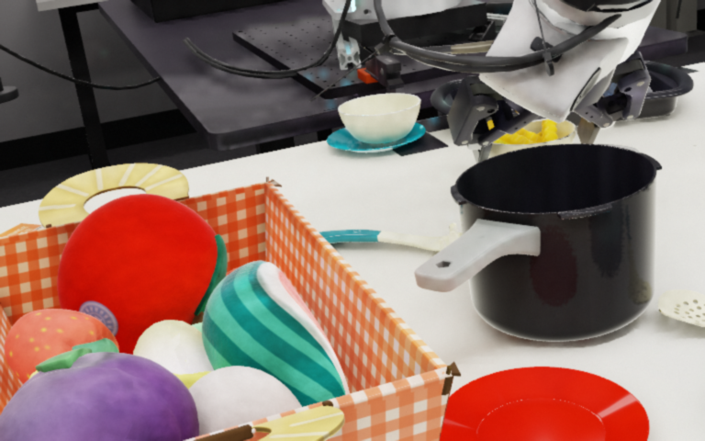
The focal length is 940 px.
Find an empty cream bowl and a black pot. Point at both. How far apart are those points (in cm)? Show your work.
Empty cream bowl: pixel (380, 123), depth ≈ 90.1 cm
Black pot: pixel (590, 257), depth ≈ 50.3 cm
Difference across the image ≈ 15.1 cm
Depth difference = 90.1 - 50.3 = 39.8 cm
Straight-line distance = sqrt(difference across the image^2 + depth difference^2) = sqrt(15.1^2 + 39.8^2) = 42.6 cm
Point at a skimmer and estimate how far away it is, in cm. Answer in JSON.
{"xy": [686, 310], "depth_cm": 53.9}
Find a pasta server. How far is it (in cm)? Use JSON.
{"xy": [330, 236], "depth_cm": 70.2}
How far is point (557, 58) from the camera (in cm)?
59.0
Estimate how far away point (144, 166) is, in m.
0.563
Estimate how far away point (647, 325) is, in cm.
54.1
